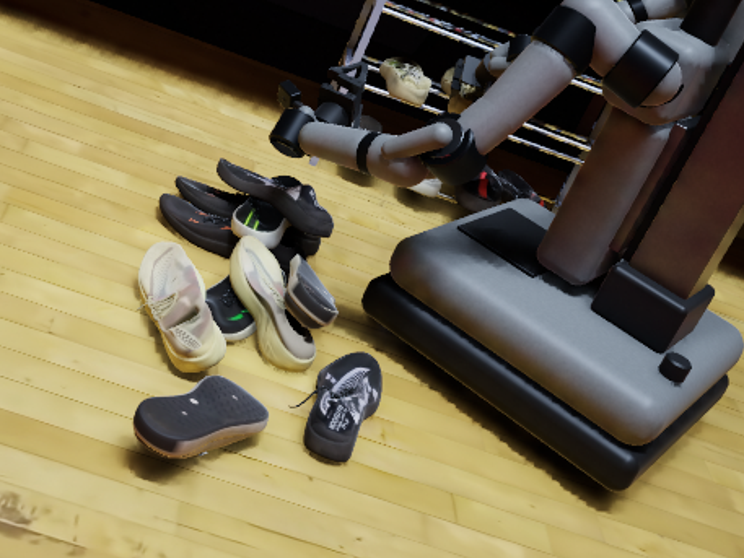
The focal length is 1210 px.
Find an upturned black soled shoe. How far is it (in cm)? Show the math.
Pixel: (166, 418)
Edge pixels: (189, 390), (211, 450)
Apparent span = sqrt((211 - 189)^2 + (450 - 390)^2) = 64 px
Real span ≈ 7.9 cm
Distance from the camera = focal length * real span / apparent span = 1210 * 7.9 / 64 = 149.4 cm
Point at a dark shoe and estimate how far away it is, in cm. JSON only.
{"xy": [212, 241], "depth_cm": 199.2}
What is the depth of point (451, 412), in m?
1.830
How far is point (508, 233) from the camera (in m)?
1.997
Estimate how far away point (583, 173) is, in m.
1.832
